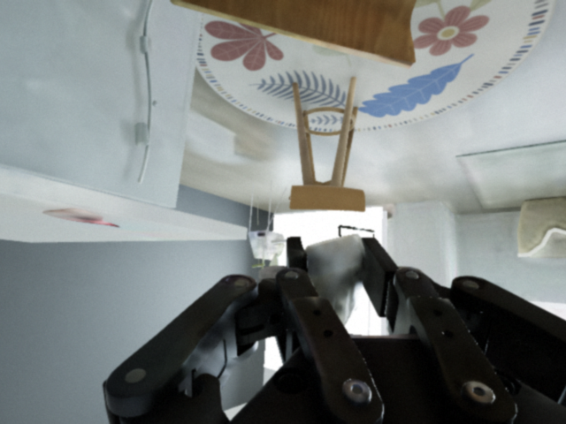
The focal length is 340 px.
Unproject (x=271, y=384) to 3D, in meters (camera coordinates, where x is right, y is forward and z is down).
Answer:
(-0.003, 0.080, 0.041)

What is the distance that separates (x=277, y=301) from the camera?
0.385 ft

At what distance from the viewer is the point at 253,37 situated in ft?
4.810

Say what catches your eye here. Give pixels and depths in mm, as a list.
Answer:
- stool [315, 193]: 1591 mm

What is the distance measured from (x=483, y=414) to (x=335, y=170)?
1667mm

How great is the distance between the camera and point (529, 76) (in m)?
1.656

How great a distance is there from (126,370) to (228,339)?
0.034 meters

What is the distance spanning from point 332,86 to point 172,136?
1.250 meters

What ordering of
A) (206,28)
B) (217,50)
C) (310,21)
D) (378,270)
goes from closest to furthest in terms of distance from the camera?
(378,270)
(310,21)
(206,28)
(217,50)

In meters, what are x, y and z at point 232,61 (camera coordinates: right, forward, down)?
(-0.248, 1.635, -0.732)

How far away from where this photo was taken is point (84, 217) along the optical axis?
72.8 cm

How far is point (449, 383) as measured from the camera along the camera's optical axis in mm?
74

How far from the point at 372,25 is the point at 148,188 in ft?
1.719

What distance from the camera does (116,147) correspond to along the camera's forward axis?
0.663 m

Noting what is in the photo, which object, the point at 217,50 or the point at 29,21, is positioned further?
the point at 217,50

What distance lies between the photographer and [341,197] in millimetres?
1587

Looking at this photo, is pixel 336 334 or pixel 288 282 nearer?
pixel 336 334

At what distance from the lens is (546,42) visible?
143.2 centimetres
